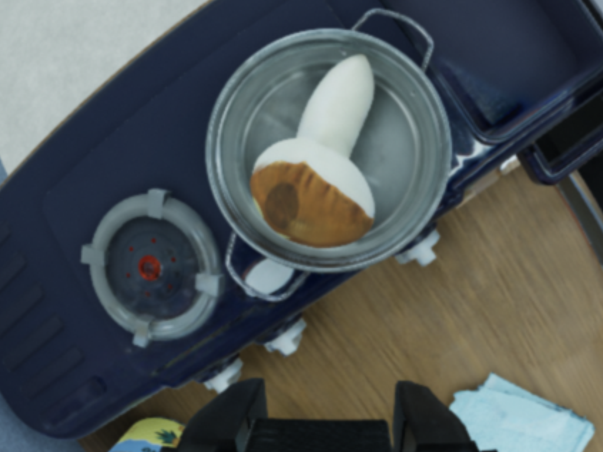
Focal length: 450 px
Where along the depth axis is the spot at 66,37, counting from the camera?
In camera coordinates, the spot at 66,37 has a depth of 99.4cm.

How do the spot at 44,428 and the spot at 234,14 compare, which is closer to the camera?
Between the spot at 44,428 and the spot at 234,14, the one closer to the camera is the spot at 234,14.

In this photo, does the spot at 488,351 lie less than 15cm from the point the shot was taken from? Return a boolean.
False

